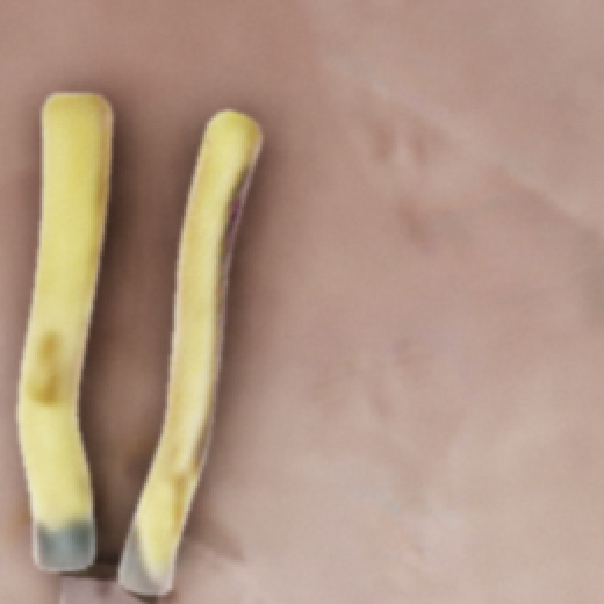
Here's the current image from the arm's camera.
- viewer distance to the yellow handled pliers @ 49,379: 14.8 centimetres.
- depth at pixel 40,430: 15.0 centimetres.
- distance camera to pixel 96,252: 15.0 centimetres.
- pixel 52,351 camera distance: 14.7 centimetres.
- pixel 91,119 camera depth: 14.2 centimetres.
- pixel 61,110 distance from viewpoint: 14.0 centimetres.
